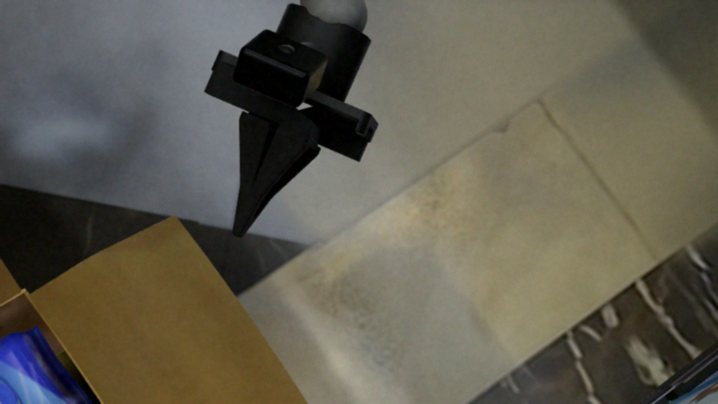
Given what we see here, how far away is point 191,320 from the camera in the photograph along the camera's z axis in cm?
97.0

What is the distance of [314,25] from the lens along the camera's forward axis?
2.654ft

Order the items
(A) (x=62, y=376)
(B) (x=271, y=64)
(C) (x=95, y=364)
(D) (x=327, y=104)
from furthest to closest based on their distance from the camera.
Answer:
1. (A) (x=62, y=376)
2. (C) (x=95, y=364)
3. (D) (x=327, y=104)
4. (B) (x=271, y=64)

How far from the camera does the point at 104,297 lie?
0.948 m

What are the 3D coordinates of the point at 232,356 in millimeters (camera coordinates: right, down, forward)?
(-92, 113, 972)

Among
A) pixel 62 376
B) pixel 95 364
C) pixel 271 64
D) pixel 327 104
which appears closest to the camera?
pixel 271 64

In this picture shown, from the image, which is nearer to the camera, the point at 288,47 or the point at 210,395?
the point at 288,47

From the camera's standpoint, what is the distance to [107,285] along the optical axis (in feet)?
3.123

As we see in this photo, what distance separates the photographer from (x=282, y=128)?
80.2cm

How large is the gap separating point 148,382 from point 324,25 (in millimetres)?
295

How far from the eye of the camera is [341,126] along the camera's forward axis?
0.847 metres

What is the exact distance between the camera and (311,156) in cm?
85.0

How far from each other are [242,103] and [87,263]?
0.718 feet

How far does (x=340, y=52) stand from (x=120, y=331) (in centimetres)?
27.4

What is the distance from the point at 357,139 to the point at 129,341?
0.766 ft

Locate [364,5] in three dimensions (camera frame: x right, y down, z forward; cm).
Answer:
(0.3, -12.4, 84.1)

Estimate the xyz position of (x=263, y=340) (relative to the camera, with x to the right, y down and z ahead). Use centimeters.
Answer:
(-7.1, 10.3, 99.3)

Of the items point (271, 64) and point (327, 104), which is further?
point (327, 104)

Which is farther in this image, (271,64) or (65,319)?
(65,319)

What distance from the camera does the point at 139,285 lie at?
96.3 cm

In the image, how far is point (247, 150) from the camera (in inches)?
31.90

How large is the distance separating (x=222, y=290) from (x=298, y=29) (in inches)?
10.26

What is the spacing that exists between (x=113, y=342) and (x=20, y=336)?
90mm
